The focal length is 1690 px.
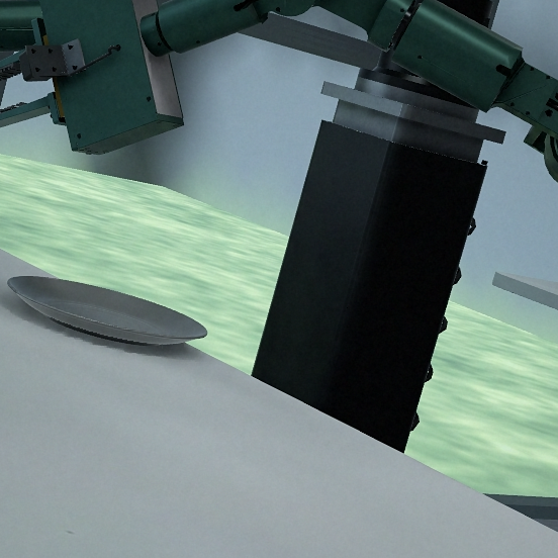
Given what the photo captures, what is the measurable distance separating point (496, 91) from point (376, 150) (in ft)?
1.35

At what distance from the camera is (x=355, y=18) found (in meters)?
1.37

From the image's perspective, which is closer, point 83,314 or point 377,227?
point 83,314

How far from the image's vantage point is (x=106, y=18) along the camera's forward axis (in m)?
1.40

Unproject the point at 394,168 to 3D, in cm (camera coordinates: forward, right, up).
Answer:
(172.3, 11.8, 11.3)

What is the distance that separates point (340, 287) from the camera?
1.75m

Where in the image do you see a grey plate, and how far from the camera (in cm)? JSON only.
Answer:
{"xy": [107, 317], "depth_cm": 151.4}

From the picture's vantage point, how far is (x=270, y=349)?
1.83 m

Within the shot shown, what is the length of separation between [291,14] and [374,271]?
0.46m

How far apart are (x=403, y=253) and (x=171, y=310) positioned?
0.30 m

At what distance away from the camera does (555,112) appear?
134.6 cm

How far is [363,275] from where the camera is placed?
173.7cm

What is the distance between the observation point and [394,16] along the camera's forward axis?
1.34m

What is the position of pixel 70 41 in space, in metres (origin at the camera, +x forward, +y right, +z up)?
(1.409, -0.174, 0.198)

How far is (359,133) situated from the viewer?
176.2 cm

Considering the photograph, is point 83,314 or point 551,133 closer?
point 551,133

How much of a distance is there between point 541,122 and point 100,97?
36.1cm
